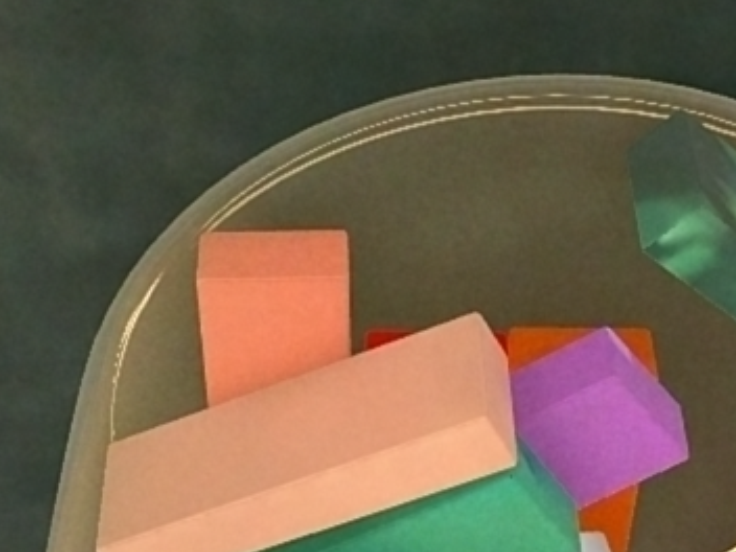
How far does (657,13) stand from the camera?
0.579 feet

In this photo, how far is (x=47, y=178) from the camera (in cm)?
18.9

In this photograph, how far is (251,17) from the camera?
0.176 m

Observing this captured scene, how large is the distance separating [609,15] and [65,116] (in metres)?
0.052

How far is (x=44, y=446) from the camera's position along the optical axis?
0.215 meters

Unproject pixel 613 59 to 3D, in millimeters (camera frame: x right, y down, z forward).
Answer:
(23, -20, 180)

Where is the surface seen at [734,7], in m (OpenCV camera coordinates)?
(0.033, -0.024, 0.176)

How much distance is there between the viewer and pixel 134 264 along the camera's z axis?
19.7 centimetres

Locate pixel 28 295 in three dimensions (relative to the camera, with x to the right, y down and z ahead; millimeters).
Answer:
(-35, 2, 199)

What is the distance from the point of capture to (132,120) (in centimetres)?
18.4

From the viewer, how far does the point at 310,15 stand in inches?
6.93

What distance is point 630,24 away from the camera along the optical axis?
0.177 metres

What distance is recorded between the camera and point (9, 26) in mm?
176
